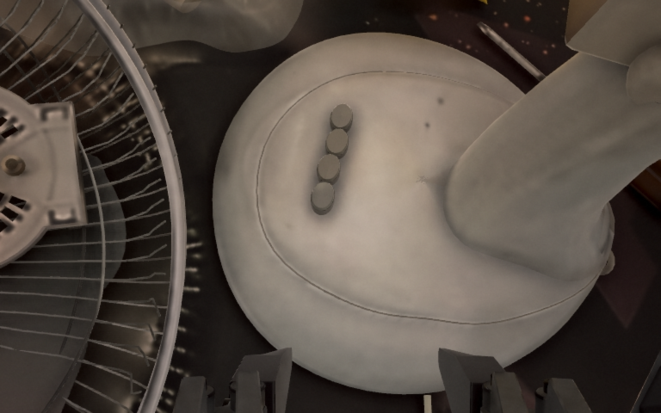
The wire guard @ (71, 370) and the white vented motor cap @ (27, 157) are 112 millimeters apart.
The distance from the white wire fan grille @ (93, 18) to the white fan stand @ (355, 236) is 174 millimeters.
In camera coordinates, the wire guard @ (71, 370) has a depth of 301 millimeters.
Along the camera's viewing axis, the white wire fan grille @ (93, 18) is 303 millimeters out.
The z-distance from the camera to the white fan stand @ (355, 236) is 337 millimeters.
The white vented motor cap @ (27, 157) has a depth from the camera of 318 millimeters.
The photo places the surface at (596, 340) at a depth of 386 millimeters.
